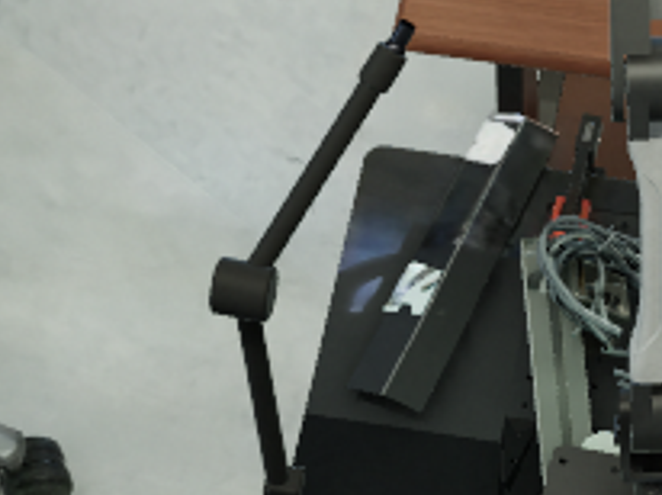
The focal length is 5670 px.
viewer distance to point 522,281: 14.7 ft
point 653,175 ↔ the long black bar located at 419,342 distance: 1.3 ft
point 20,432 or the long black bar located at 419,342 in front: the long black bar located at 419,342
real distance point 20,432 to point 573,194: 2.8 ft
